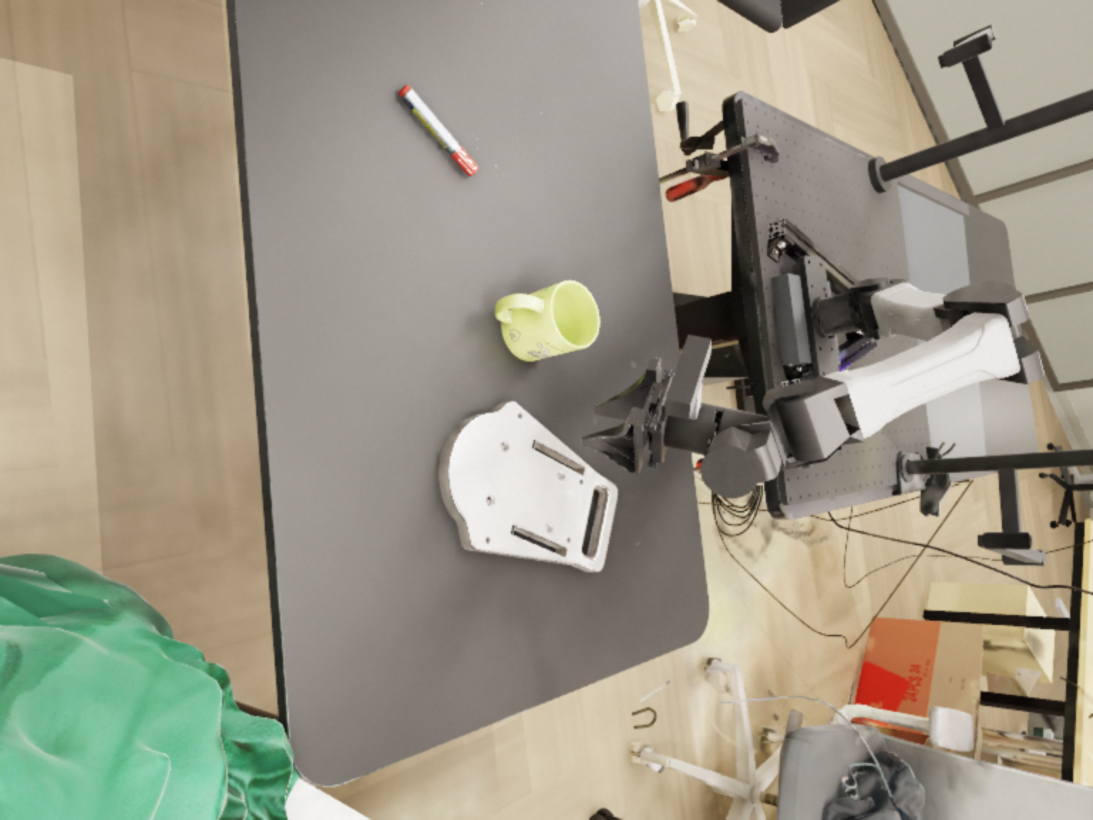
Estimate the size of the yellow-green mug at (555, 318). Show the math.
True size ≈ 12.5 cm
Edges: (502, 333), (597, 308)
Size in pixels = sqrt((597 - 502)^2 + (333 - 308)^2) = 98 px
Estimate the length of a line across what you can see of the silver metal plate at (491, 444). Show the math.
True size ≈ 17.3 cm
Edges: (514, 556), (539, 421)
Size in pixels = sqrt((539 - 514)^2 + (556 - 421)^2) = 137 px
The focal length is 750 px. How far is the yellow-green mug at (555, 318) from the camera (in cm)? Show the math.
Distance from the camera = focal length * true size / size in pixels = 750 * 12.5 / 98 = 95.7 cm
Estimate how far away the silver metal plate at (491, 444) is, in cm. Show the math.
Distance from the camera = focal length * true size / size in pixels = 750 * 17.3 / 137 = 94.7 cm
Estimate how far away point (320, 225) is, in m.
0.80
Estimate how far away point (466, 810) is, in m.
1.71
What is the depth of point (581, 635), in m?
0.98
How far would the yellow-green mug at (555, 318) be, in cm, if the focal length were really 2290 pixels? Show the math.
Distance from the camera = focal length * true size / size in pixels = 2290 * 12.5 / 98 = 292.1 cm
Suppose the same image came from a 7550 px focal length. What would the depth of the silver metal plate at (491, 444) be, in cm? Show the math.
Distance from the camera = focal length * true size / size in pixels = 7550 * 17.3 / 137 = 953.4 cm
